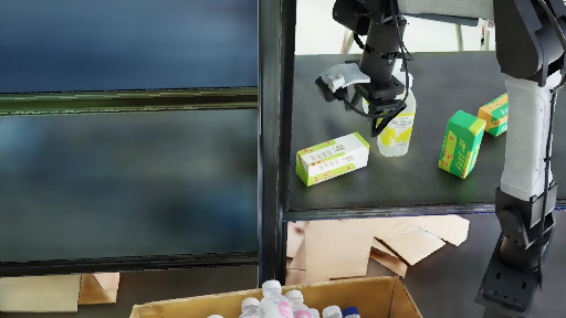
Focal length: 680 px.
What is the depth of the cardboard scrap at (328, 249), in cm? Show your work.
True span ≈ 16.4 cm
Edges: (305, 250), (370, 248)
Span in pixels = √((370 - 305)² + (250 - 248)²) = 65 px
Distance from the camera = focal length × true span / span in pixels = 680 × 16.4 / 65 = 171.6 cm
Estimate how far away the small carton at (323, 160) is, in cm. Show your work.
True span ≈ 13.9 cm
Edges: (296, 170), (369, 146)
Span in pixels = √((369 - 296)² + (170 - 146)²) = 77 px
Distance from the camera = focal length × true span / span in pixels = 680 × 13.9 / 77 = 122.8 cm
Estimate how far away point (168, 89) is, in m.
0.990
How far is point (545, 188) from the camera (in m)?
0.992
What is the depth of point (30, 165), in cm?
140.7
